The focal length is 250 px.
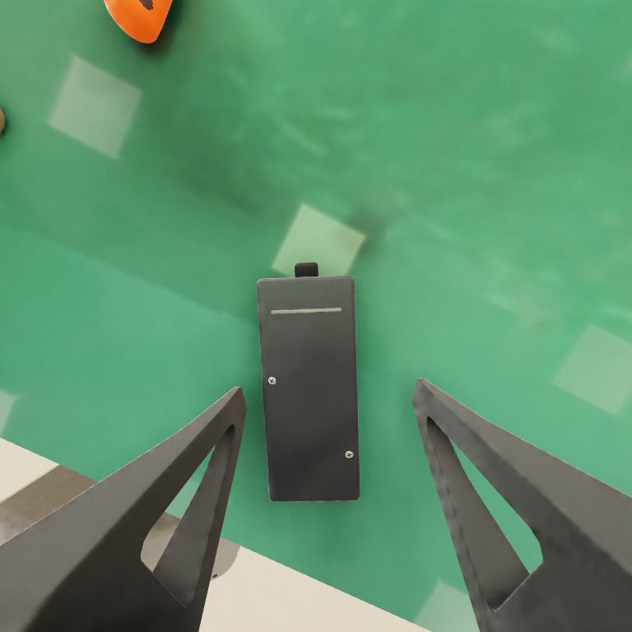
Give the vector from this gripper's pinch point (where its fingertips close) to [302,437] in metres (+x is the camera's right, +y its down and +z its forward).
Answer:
(-0.011, 0.021, 0.004)

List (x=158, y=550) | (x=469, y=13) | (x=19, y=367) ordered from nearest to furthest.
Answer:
(x=469, y=13) → (x=19, y=367) → (x=158, y=550)

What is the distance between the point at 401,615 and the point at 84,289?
0.276 m

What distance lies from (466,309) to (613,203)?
0.304ft

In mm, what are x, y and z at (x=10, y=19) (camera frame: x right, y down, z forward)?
(-163, -158, 134)

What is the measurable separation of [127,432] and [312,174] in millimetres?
186

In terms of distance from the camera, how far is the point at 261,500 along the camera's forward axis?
153 millimetres

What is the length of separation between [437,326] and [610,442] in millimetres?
120

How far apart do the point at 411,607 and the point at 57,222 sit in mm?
313

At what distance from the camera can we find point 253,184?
137 mm

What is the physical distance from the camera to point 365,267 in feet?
0.457

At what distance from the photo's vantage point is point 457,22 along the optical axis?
5.03 inches

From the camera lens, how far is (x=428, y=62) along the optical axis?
130 mm

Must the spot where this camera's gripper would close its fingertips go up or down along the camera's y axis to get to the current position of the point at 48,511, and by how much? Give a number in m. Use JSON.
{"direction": "down", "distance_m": 0.201}

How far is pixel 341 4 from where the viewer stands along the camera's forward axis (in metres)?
0.129

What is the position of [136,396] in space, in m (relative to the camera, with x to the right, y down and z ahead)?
(-0.107, 0.048, 0.150)

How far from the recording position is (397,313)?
0.462ft

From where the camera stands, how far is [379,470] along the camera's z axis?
0.489 ft

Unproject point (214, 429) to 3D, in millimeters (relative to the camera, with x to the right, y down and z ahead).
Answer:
(-34, 38, 83)

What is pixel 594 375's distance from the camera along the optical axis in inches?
5.53

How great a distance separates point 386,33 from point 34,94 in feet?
0.628

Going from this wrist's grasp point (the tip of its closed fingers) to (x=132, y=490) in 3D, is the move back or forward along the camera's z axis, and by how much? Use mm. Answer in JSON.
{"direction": "back", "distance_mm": 55}

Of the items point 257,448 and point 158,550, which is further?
point 158,550

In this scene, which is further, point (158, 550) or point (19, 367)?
point (158, 550)

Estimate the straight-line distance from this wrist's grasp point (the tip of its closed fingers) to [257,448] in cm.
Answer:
7.3

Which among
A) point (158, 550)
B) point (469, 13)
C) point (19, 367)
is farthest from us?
point (158, 550)
